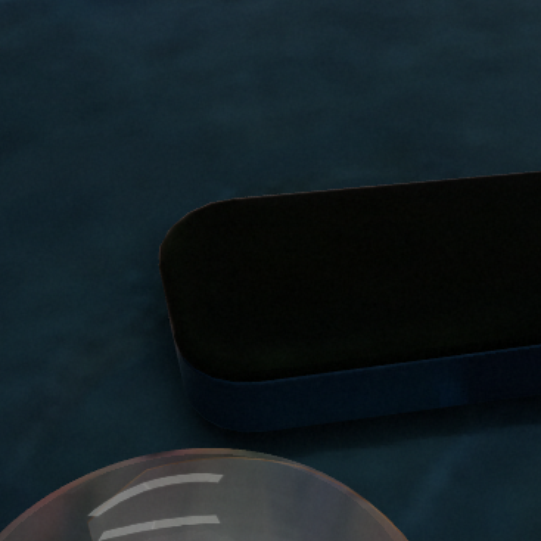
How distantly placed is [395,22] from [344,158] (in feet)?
0.238

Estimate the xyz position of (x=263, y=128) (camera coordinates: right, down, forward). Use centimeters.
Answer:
(-0.2, -4.1, 39.2)

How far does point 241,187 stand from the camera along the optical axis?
0.372 m

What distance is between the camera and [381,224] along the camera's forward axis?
32.0cm

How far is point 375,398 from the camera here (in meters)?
0.301

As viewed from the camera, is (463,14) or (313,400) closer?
(313,400)

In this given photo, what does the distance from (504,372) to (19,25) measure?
222 millimetres

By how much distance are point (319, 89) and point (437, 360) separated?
0.135m

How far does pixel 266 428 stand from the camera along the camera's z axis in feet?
0.995

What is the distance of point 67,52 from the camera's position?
429 mm

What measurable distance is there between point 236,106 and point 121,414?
0.402ft

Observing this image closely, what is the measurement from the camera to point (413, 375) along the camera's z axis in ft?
0.975

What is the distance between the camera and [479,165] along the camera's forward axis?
1.221 feet

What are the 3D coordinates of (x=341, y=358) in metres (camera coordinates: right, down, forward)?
(0.015, 0.019, 0.292)

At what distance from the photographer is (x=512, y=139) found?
1.247 feet

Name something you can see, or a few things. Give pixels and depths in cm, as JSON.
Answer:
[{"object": "whiteboard eraser", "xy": [298, 266], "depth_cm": 31.1}]

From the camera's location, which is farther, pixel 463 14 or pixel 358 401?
pixel 463 14
